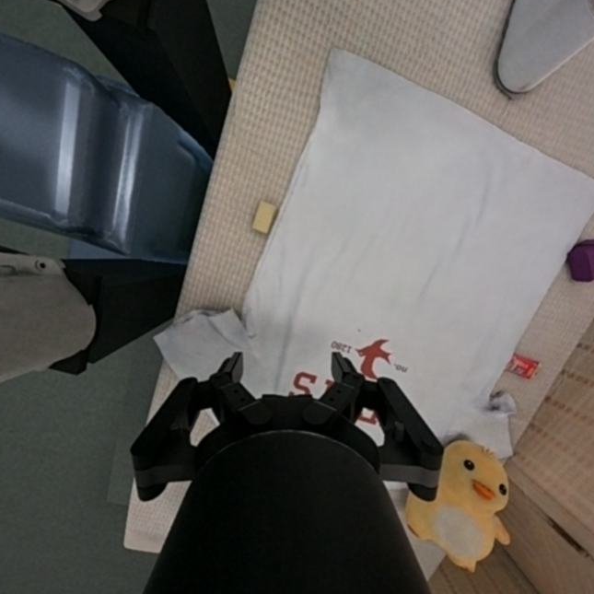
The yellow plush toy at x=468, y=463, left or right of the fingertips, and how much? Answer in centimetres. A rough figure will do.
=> 31 cm right
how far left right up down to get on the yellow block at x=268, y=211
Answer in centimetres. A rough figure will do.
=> 3 cm left / 16 cm up
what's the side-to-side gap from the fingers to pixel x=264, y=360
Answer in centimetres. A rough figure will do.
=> 4 cm left
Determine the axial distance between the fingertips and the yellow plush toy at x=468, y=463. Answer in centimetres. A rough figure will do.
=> Approximately 12 cm
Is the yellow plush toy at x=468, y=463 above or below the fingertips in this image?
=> Below
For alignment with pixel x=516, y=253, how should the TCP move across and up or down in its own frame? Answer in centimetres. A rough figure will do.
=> 38 cm right / 10 cm up
